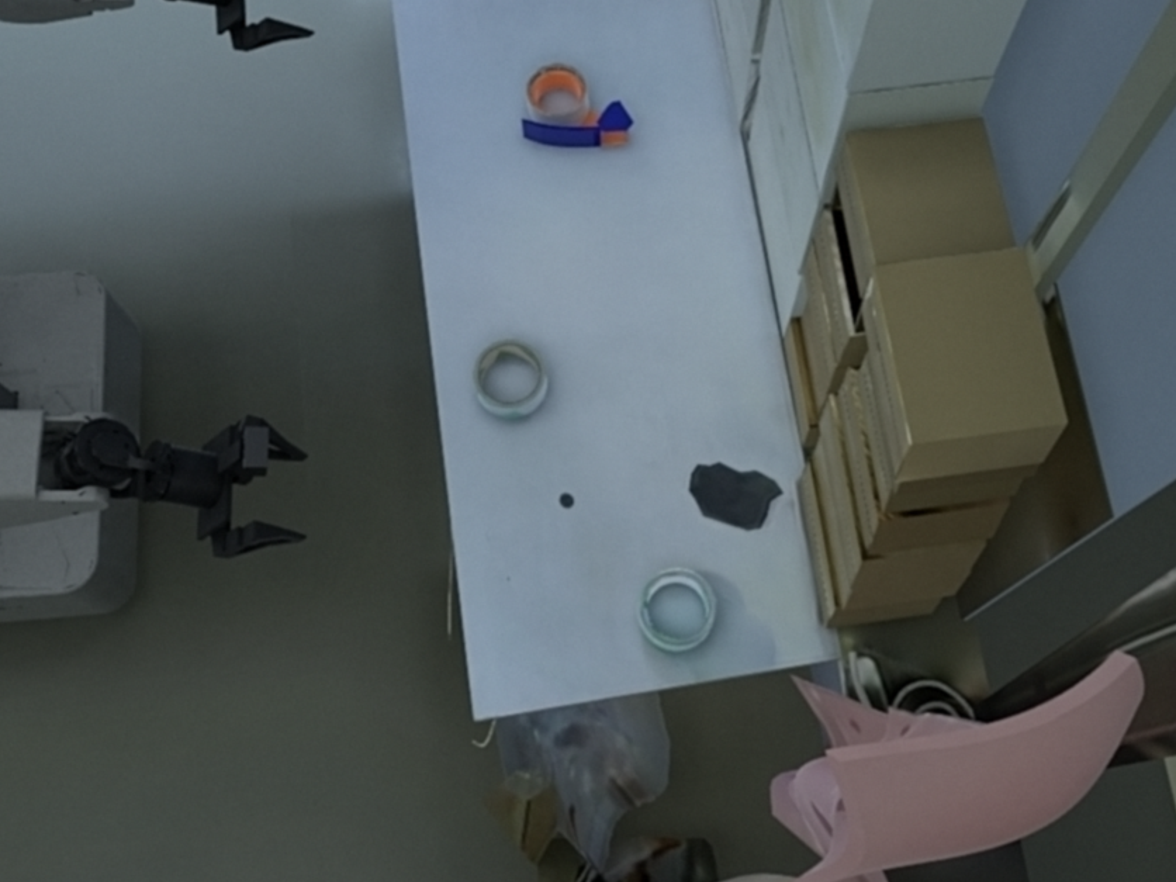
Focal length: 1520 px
[request] Before I do anything, I need to know how wide the brown box near x=943, y=388 is. Tell me briefly.
[reply] 0.5 feet
